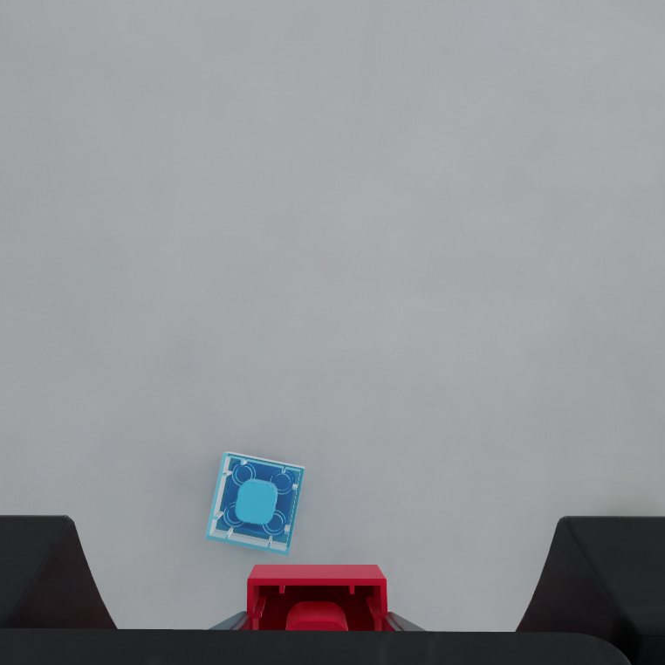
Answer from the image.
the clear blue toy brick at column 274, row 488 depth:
245 mm.
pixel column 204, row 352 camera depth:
271 mm.
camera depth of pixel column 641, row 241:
290 mm.
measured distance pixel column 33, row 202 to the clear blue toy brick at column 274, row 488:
169 mm.
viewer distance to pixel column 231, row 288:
276 mm.
